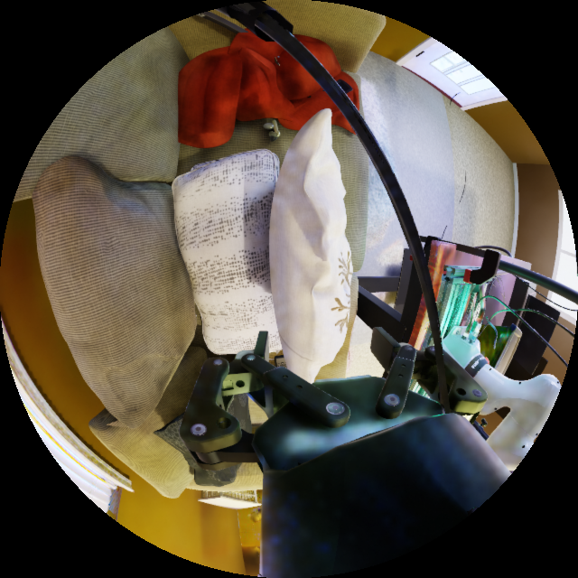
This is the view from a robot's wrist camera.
> How far back from the lens is the sofa back cushion @ (129, 301), in millimeters?
The distance between the lens and the sofa back cushion @ (129, 301) is 294 millimetres.
> Does the white pillow @ (307, 234) sit beyond the 100 millimetres mark from the camera?
Yes.
> What's the z-distance of pixel (459, 236) from the camera, in millimeters?
Seen from the camera, pixel (459, 236) lies at a depth of 1206 millimetres.
